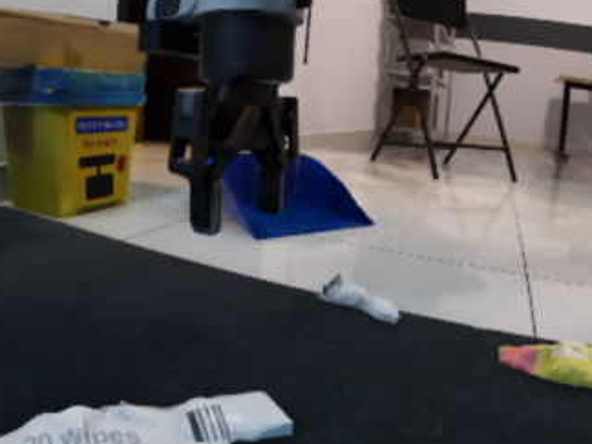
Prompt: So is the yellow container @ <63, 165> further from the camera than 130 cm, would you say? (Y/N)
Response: N

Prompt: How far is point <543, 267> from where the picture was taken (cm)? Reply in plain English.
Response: 71.4 cm.

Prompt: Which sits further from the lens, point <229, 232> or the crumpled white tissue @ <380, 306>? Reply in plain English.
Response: Probably point <229, 232>.

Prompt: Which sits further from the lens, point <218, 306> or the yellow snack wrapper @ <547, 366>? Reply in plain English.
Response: My answer is point <218, 306>.

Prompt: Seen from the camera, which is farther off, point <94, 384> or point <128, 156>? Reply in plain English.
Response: Point <128, 156>, I'd say.

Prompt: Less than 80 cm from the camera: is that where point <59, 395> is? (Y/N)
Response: Y

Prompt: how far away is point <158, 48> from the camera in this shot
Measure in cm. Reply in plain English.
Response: It's 33.4 cm away.

